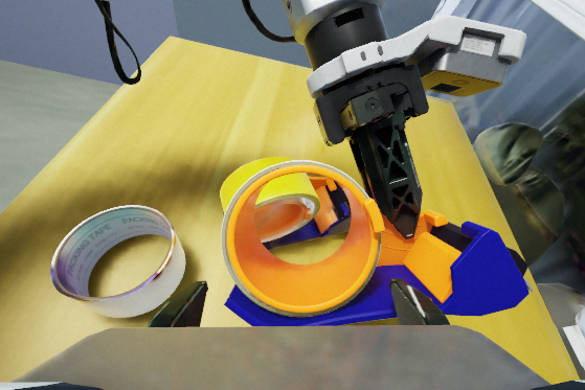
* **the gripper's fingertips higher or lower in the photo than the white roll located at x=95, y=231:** lower
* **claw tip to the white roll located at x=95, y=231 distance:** 0.215 m
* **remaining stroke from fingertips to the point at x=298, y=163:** 0.031 m
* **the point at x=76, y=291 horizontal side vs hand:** left
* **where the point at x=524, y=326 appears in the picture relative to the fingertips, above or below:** below
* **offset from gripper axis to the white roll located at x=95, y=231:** left 0.181 m, down 0.048 m
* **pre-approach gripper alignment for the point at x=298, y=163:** left 0.001 m, up 0.047 m
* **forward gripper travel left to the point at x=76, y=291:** 0.066 m
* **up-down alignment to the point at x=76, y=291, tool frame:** down 0.077 m
